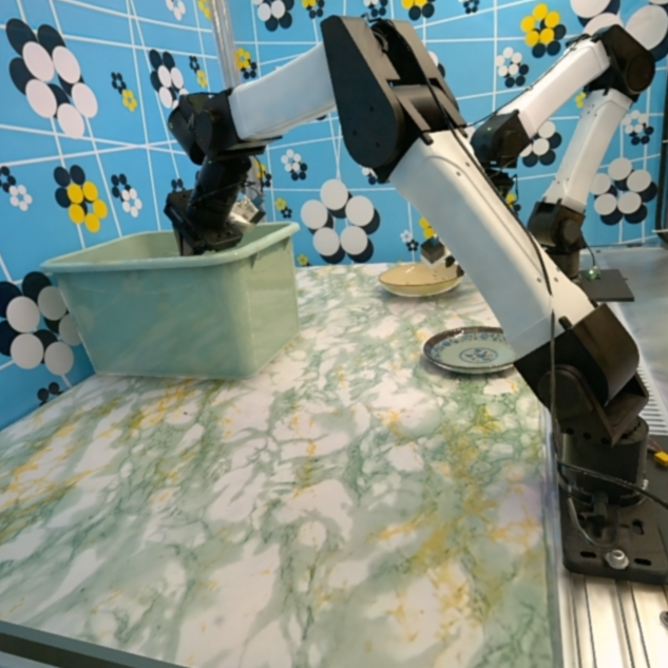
[request] is the camera less than 1 m away from the blue grey plate @ 496,356
Format: JSON
[reply] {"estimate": true}
[request] Is the surface at 521,357 more remote from the camera than the green plastic bin @ 142,279? Format: JSON
[reply] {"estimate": false}
[request] Compute the depth of the surface at 32,447 in camera coordinates. Use metres. Format: JSON
[reply] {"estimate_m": 0.659}
